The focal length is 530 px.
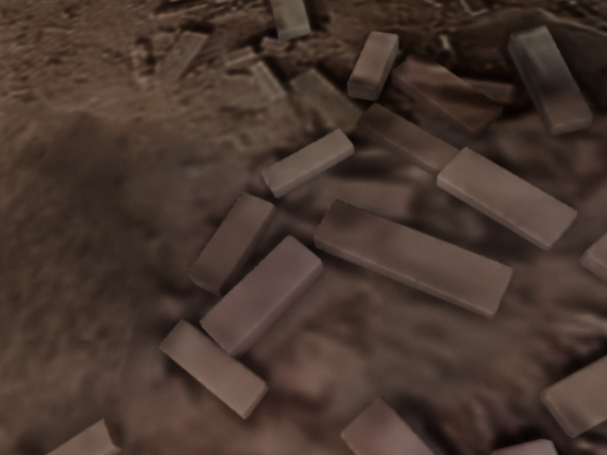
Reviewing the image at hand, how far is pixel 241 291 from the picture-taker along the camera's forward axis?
336mm

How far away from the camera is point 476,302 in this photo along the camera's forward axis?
12.10 inches

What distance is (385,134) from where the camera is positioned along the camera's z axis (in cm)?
37.9

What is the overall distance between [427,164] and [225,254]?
149 millimetres

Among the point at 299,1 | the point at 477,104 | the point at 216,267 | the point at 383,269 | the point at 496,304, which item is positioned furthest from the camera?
the point at 299,1

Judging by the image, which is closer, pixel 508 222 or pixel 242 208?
pixel 508 222

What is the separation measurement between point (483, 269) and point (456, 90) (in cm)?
14.3

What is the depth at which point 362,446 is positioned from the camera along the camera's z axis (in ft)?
0.900

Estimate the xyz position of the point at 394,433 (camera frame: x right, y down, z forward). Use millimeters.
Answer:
(47, 106, 275)

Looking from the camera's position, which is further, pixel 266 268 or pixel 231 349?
pixel 266 268

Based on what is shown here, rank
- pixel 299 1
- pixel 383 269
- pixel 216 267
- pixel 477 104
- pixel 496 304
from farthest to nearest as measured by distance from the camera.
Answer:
pixel 299 1
pixel 477 104
pixel 216 267
pixel 383 269
pixel 496 304

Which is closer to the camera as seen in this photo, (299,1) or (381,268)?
(381,268)

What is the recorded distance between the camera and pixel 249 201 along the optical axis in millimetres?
375

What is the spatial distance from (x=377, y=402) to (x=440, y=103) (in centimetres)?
21.6

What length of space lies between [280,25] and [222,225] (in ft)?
0.668

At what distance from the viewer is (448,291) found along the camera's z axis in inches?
12.33

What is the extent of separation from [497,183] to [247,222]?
0.543ft

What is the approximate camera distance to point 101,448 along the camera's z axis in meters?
0.311

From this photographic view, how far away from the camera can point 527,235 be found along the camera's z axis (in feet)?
1.068

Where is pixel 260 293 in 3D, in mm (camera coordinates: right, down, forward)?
(-27, 41, 333)

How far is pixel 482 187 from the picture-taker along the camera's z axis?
343 mm

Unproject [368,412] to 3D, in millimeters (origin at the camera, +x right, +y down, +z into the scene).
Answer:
(34, 98, 282)

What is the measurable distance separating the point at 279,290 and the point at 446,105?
179 mm
